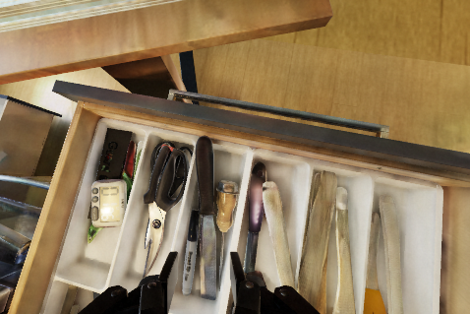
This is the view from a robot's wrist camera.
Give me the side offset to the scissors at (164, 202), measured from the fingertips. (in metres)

left: 0.074 m

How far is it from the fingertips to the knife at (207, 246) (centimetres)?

17.6 cm

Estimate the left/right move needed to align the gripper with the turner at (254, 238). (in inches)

right: 3.3 in

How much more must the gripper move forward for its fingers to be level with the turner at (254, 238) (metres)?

0.170 m

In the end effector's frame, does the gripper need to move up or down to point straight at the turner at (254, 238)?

down

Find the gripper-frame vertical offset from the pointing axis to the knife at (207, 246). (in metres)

down: 0.066 m

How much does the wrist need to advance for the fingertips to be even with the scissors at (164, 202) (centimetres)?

17.1 cm

